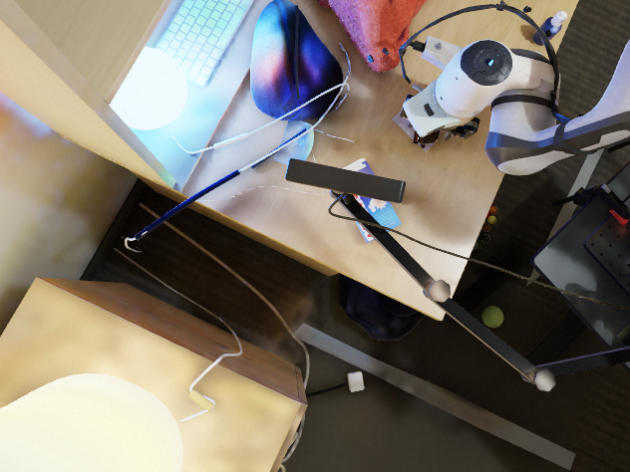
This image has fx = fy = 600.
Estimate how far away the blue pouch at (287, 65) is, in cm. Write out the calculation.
True size ≈ 19.2 cm
Edge pixels: (260, 16), (307, 101)
Apparent size = sqrt((307 - 260)^2 + (101 - 16)^2) = 97 px
Depth = focal length * true size / apparent size = 600 * 19.2 / 97 = 118.8 cm
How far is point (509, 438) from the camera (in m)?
1.845
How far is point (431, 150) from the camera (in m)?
1.198
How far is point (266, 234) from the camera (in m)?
1.126
